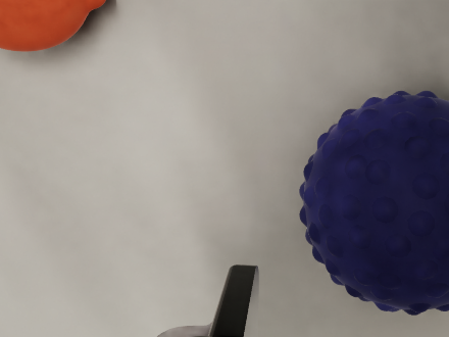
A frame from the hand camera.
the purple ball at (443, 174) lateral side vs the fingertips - Right.
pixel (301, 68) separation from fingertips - 12.9 cm.
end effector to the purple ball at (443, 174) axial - 3.9 cm.
